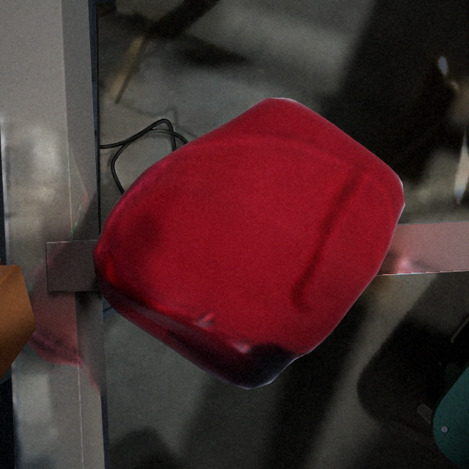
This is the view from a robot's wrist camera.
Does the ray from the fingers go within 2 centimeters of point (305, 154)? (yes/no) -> No
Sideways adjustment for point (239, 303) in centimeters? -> For point (239, 303): 0.4 centimeters to the left.
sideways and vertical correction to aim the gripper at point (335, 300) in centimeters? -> About 4.7 centimeters to the right and 9.4 centimeters down.
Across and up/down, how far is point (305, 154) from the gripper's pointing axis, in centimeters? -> The sideways and vertical offset from the gripper's axis to point (305, 154) is 2.8 centimeters to the right and 2.1 centimeters down.
